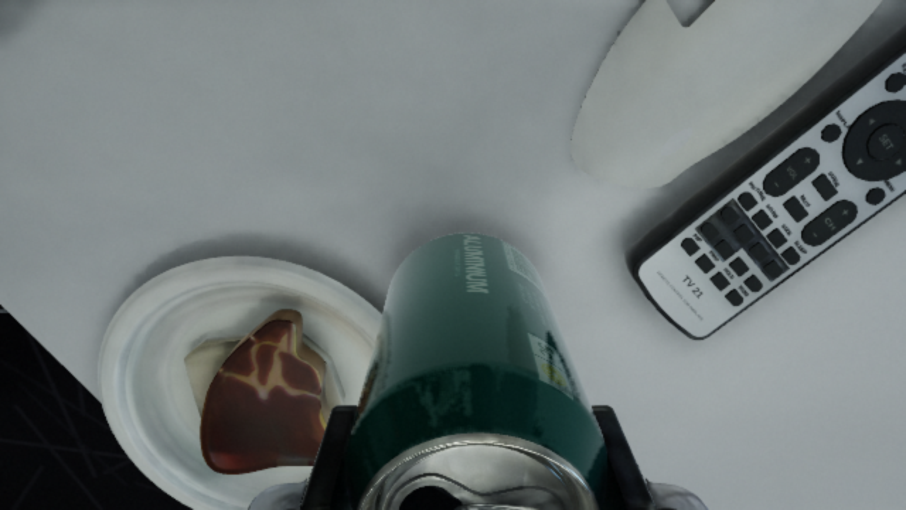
> How far must the end effector travel sideways and vertically to aim directly at the toy steak?
Left: 9.1 cm and down: 6.2 cm
> Give the fingertip-relative position of the remote control, gripper frame.
Right: 13.0 cm, up: 5.6 cm and forward: 6.7 cm
> How far am I from the white oval slab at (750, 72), measured at the fingertips?
16.8 cm
> How far must I push the gripper forward so the fingertips line up with the toy steak?
7.5 cm
